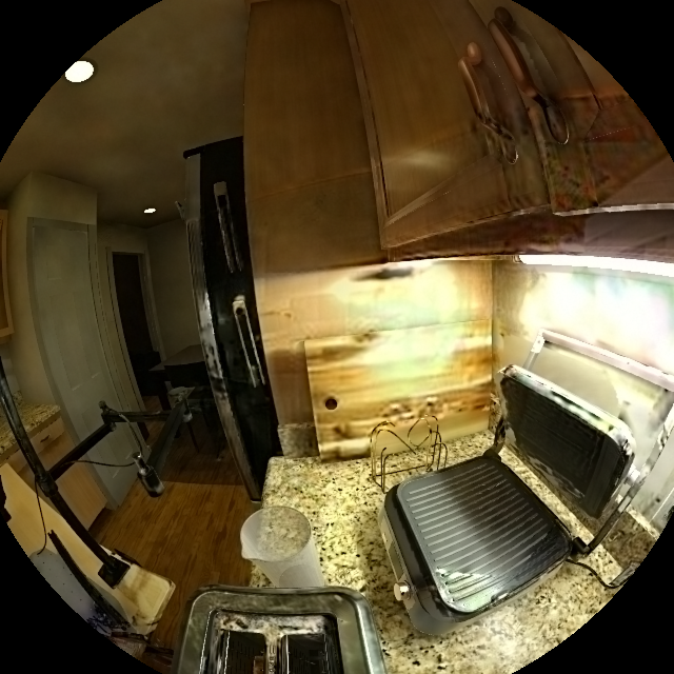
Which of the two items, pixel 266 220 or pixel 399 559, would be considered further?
pixel 266 220

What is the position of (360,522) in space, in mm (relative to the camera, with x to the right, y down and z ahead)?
(47, 365, 423)

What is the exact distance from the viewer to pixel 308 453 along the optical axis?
2.103ft

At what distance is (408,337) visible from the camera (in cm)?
59.1

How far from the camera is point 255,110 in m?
0.445

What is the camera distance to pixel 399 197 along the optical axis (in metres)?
0.385

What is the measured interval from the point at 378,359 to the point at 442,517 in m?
0.364

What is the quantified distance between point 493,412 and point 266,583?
674 millimetres

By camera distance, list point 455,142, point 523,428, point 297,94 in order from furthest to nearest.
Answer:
point 297,94, point 523,428, point 455,142

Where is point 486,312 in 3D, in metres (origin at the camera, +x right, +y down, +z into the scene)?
(0.399, -0.066, 0.620)

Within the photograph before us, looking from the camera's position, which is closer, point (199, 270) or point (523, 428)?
point (523, 428)

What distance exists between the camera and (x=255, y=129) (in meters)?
0.460

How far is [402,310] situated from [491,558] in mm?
530

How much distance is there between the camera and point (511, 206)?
0.487 feet

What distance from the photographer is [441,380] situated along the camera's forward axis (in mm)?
610

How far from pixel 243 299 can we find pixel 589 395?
75.3 centimetres

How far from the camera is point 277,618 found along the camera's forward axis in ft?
0.434

